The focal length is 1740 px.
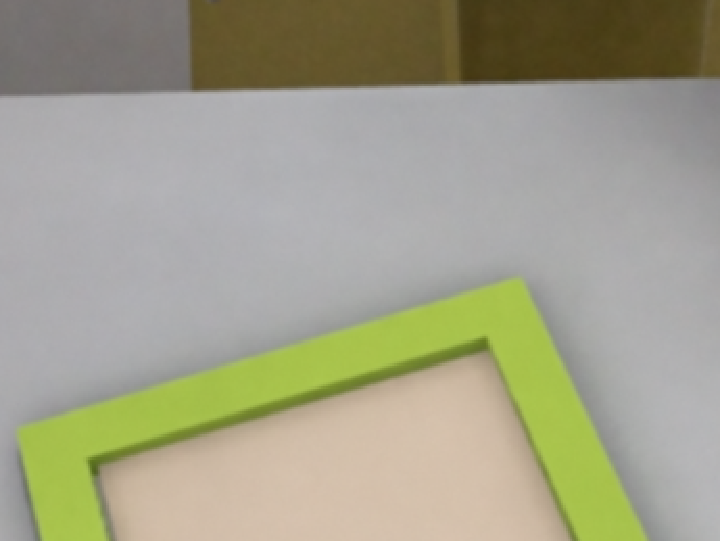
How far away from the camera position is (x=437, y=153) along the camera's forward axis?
623 millimetres

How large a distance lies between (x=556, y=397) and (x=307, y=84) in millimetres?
750

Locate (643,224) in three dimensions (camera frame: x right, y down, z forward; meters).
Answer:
(0.097, -0.016, 0.596)

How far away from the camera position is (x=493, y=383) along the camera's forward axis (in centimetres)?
54.8

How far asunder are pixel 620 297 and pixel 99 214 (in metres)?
0.186

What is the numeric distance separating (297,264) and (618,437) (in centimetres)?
12.7

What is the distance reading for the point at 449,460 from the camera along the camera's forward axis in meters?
0.532

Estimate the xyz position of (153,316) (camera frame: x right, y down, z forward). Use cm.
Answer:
(-7.0, 1.5, 58.8)

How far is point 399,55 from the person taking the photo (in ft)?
4.167

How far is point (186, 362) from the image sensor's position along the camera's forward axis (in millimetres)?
575

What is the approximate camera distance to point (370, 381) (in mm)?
552

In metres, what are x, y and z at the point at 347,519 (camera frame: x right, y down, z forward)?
(-0.004, 0.074, 0.522)

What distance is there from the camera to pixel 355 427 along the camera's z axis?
1.778 ft

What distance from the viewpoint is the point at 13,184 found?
630 millimetres

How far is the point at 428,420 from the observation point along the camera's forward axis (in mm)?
541
